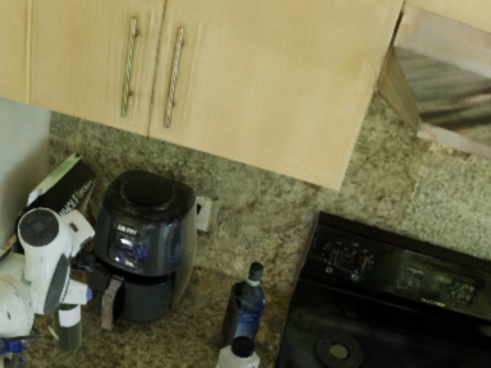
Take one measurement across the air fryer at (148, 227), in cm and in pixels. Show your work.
Real size ≈ 40.1 cm
Edge pixels: (121, 319), (164, 176)
Apparent size = √((164 - 121)² + (319 - 176)²) = 149 px
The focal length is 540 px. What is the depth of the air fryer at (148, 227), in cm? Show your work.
Depth = focal length × real size / apparent size = 540 × 40.1 / 149 = 145.3 cm
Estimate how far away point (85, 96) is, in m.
1.061
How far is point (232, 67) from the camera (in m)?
0.973
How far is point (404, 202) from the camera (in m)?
1.399
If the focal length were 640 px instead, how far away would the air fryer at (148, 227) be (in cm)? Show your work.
Depth = focal length × real size / apparent size = 640 × 40.1 / 149 = 172.2 cm
